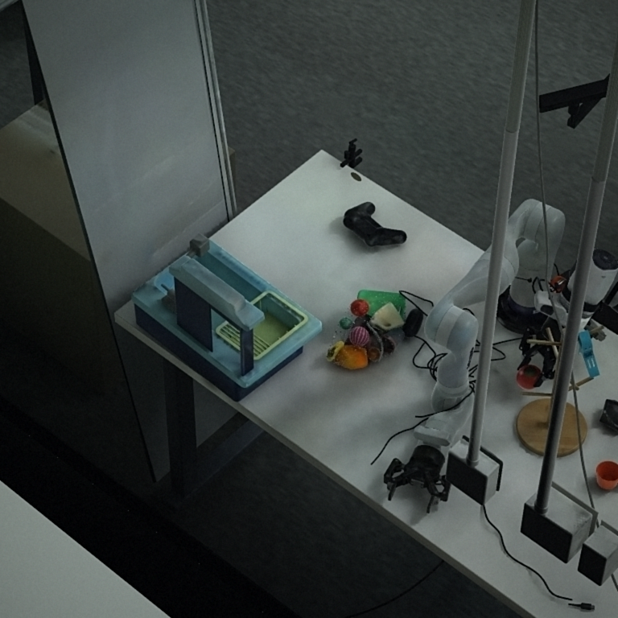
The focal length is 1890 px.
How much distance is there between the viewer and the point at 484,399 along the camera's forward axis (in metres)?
3.68

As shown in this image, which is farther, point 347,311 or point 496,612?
point 496,612

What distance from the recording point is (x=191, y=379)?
15.852 feet

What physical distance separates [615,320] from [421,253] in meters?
1.06

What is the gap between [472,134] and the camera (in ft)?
20.18

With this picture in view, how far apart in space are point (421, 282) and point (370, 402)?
401 millimetres

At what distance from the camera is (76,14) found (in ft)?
13.61

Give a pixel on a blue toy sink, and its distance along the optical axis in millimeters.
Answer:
(201, 273), 4218 millimeters

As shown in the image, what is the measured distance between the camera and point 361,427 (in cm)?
437.3

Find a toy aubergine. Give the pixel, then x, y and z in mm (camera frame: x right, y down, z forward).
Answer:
(411,331), at (245, 53, 4522)

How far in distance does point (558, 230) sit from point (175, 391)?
1.10m

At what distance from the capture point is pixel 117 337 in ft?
15.72

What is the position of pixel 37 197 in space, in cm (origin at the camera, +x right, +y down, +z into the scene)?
(-73.8, -30.3, 514.2)

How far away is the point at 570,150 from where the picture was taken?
6109mm

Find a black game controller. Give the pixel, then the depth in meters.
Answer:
(361, 224), 4.733 meters

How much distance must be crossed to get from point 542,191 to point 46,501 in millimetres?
2100

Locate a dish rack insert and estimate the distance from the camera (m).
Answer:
[265,335], 4.479 m

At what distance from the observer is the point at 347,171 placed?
491.8cm

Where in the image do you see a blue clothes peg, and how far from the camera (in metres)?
(594, 370), 4.186 metres

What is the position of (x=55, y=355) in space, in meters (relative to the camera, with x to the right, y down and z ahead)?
(-0.737, 0.134, 5.497)

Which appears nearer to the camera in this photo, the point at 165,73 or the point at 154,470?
the point at 165,73

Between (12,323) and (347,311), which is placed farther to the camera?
(12,323)
